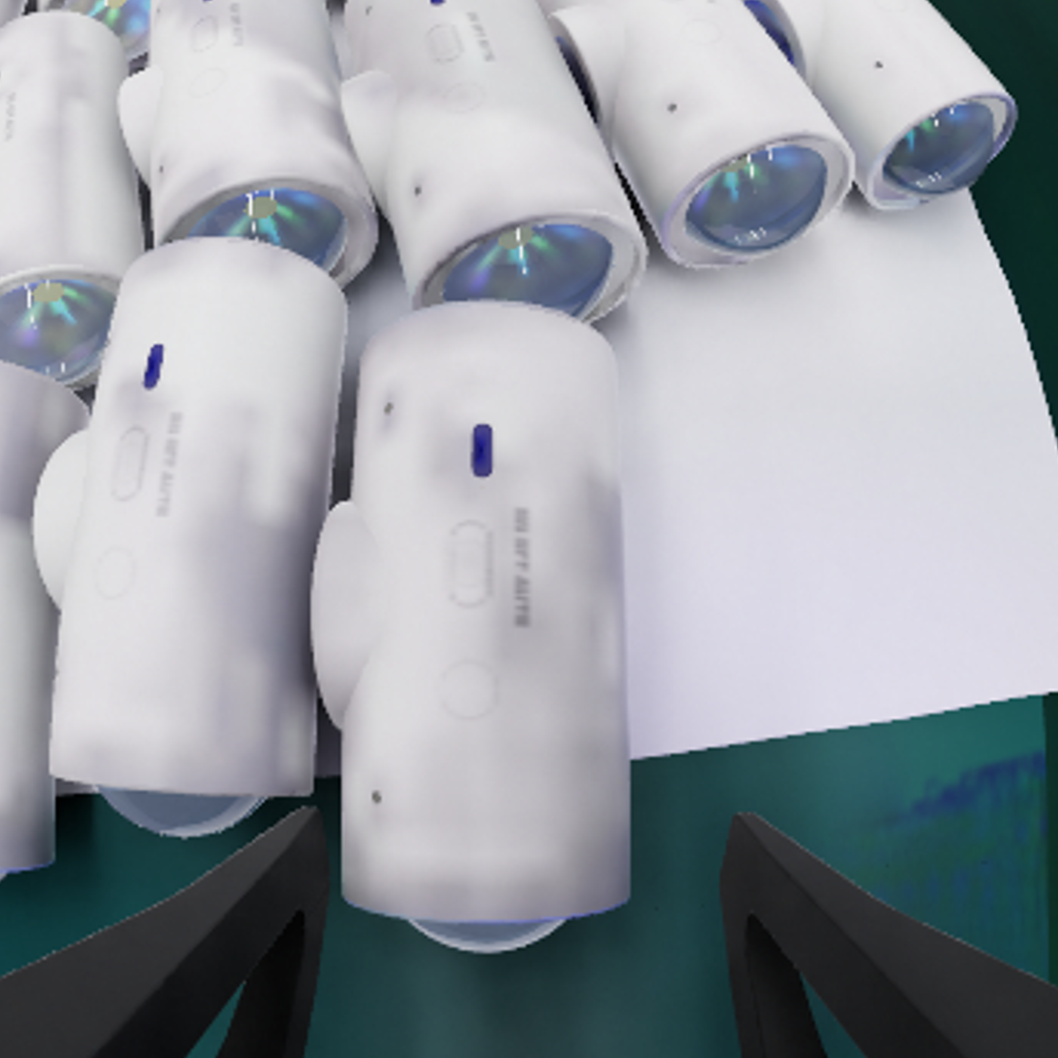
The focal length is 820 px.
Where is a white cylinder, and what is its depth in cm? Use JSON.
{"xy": [465, 813], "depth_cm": 10.9}
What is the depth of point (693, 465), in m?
0.172
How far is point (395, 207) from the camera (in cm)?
15.1
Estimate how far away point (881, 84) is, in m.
0.151
